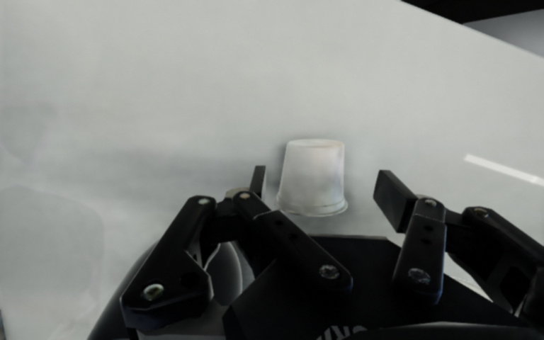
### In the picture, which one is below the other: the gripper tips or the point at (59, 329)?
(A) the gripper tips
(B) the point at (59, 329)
B

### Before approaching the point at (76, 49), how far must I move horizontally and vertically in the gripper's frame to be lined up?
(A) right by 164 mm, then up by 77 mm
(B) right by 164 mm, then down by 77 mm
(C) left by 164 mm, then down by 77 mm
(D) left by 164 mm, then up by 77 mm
D

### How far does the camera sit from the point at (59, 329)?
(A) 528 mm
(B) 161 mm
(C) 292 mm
C

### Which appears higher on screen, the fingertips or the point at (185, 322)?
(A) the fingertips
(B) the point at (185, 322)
A

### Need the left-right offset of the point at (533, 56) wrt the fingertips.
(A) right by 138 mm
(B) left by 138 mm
A

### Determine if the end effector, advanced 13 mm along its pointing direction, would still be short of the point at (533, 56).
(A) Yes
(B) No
A

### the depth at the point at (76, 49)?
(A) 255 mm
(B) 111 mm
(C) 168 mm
C

